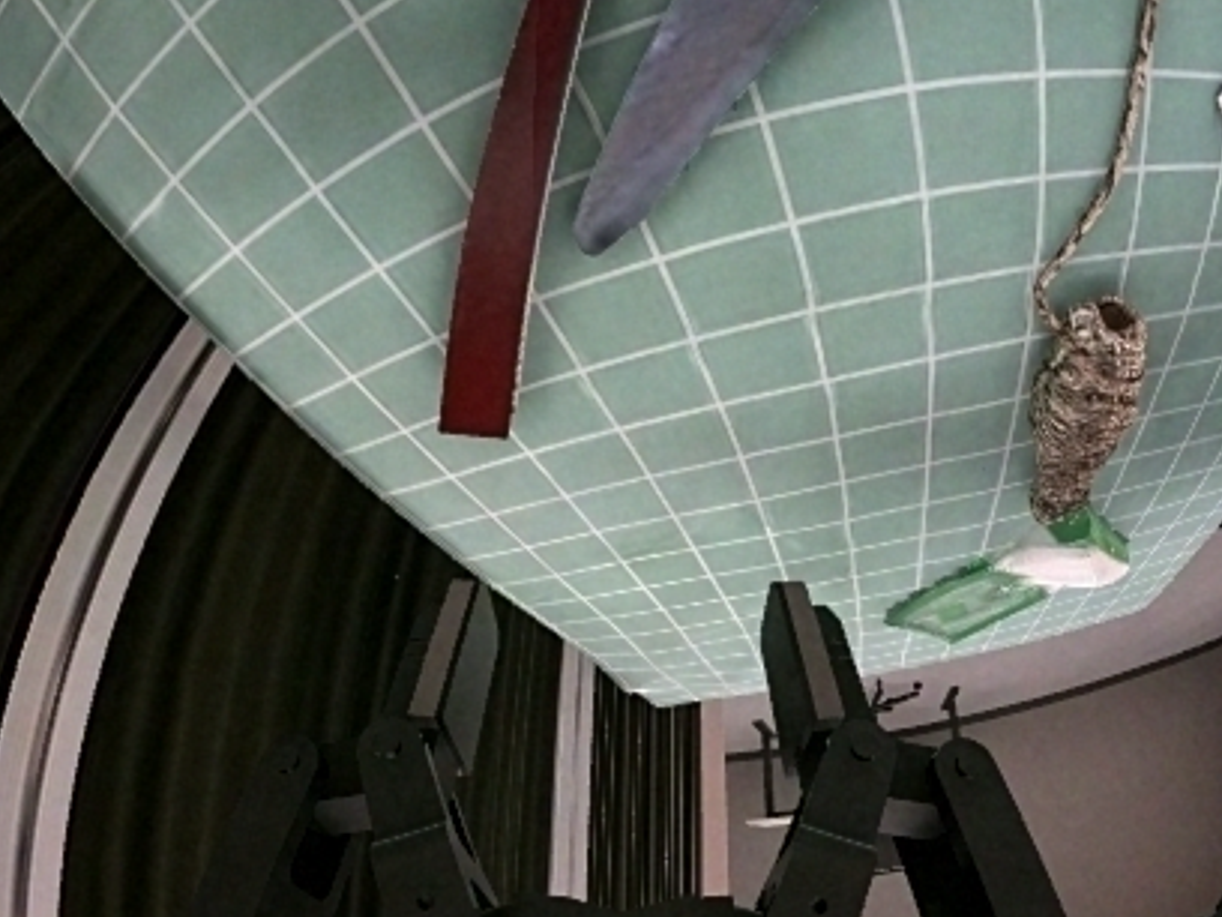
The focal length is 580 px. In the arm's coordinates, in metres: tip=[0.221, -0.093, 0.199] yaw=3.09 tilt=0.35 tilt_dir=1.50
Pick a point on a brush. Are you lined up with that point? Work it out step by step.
Brush: at (690, 79)
Where the gripper would land: (634, 288)
Error right in the picture ≈ 0.015 m
Error up in the picture ≈ 0.079 m
Picture right, in the arm's axes = (cos(yaw), sin(yaw)) = (cos(3.09), sin(3.09)) = (-0.999, 0.052)
Picture up, in the arm's axes = (-sin(yaw), cos(yaw)) = (-0.052, -0.999)
Move = error right * picture right + error up * picture up = 0.015 * (-0.999, 0.052) + 0.079 * (-0.052, -0.999) = (-0.019, -0.078) m
New position = tip + move = (0.221, -0.093) + (-0.019, -0.078) = (0.202, -0.171) m
Distance to move = sqrt((-0.019)^2 + (-0.078)^2) = 0.080 m
Lined up (within 0.02 m)? 0.080 >= 0.02, so no
